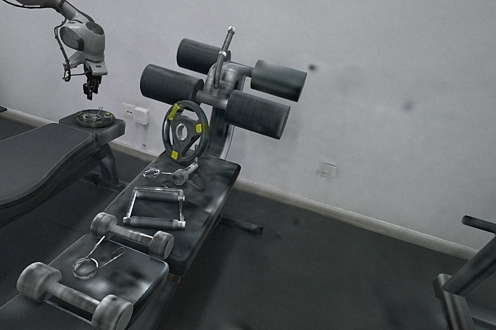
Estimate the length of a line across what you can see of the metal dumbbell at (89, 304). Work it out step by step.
True size ≈ 27.4 cm
Edges: (21, 273), (128, 322)
Apparent size = sqrt((128 - 21)^2 + (322 - 273)^2) = 118 px
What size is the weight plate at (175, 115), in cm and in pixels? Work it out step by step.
True size ≈ 25.4 cm
Edges: (185, 100), (185, 162)
Apparent size = 162 - 100 = 62 px
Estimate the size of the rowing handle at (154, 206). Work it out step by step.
True size ≈ 17.3 cm
Edges: (128, 205), (183, 209)
Apparent size = sqrt((183 - 128)^2 + (209 - 205)^2) = 55 px
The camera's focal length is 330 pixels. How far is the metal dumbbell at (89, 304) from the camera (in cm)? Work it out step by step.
Depth = focal length * true size / apparent size = 330 * 27.4 / 118 = 76.6 cm
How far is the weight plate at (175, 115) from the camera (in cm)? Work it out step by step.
Depth = focal length * true size / apparent size = 330 * 25.4 / 62 = 135.2 cm
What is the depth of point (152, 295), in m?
0.901
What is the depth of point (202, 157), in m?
1.517
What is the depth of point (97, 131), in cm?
169.5
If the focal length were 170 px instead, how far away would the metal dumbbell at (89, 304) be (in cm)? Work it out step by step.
Depth = focal length * true size / apparent size = 170 * 27.4 / 118 = 39.5 cm
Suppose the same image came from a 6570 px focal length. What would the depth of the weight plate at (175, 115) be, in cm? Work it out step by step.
Depth = focal length * true size / apparent size = 6570 * 25.4 / 62 = 2691.6 cm
